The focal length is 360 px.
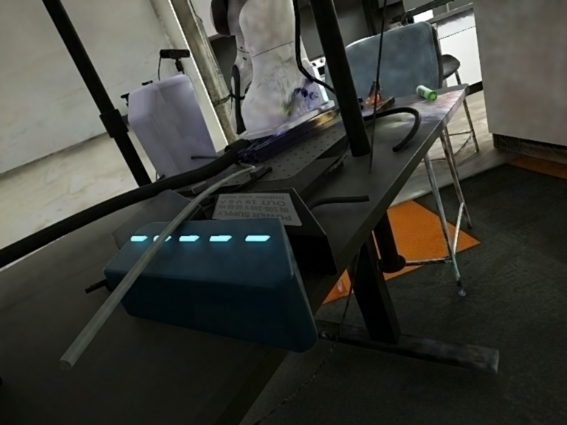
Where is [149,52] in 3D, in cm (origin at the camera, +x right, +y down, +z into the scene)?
(-58.1, -69.7, 157.7)

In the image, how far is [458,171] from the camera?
2.236m

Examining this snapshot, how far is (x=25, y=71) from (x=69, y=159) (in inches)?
15.54

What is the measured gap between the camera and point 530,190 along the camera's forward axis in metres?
1.768

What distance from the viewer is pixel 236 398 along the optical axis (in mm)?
205

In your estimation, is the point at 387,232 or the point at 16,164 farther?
the point at 16,164

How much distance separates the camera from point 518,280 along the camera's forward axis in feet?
4.171

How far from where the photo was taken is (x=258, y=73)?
725 millimetres

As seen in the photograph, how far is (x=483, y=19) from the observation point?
6.744 feet

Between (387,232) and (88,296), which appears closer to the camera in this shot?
(88,296)

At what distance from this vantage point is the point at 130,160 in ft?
2.514

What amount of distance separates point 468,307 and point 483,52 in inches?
65.33

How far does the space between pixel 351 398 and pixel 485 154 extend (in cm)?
190.7

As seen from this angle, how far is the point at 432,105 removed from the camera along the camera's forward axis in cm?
68.4

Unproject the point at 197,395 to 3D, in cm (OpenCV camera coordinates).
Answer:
(-5.1, 10.8, 21.4)

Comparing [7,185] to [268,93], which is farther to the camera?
[7,185]

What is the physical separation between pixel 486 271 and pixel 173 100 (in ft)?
4.100

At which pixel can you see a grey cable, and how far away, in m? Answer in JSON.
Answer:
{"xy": [63, 362], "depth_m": 0.171}

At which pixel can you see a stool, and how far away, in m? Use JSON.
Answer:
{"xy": [450, 149], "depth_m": 2.064}

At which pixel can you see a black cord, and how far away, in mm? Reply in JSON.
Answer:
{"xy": [404, 142], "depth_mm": 506}
